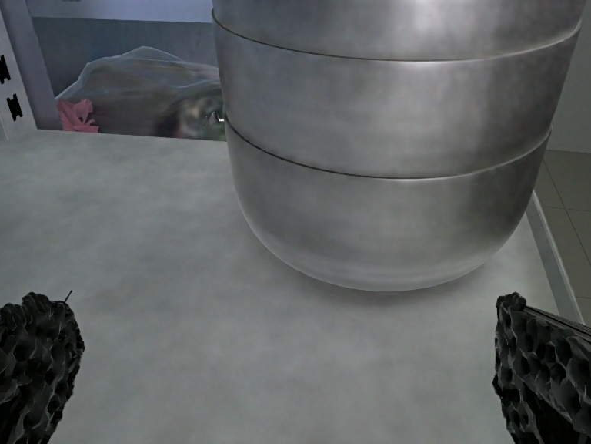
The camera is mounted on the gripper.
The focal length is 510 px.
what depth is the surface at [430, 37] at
Depth: 132 mm.

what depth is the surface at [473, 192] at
Depth: 163 mm.

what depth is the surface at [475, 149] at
Depth: 154 mm.

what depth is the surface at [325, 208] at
Depth: 169 mm.

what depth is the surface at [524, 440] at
Depth: 90 mm.

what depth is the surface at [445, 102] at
Depth: 142 mm.

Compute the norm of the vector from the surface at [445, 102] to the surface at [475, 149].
21 mm or so.

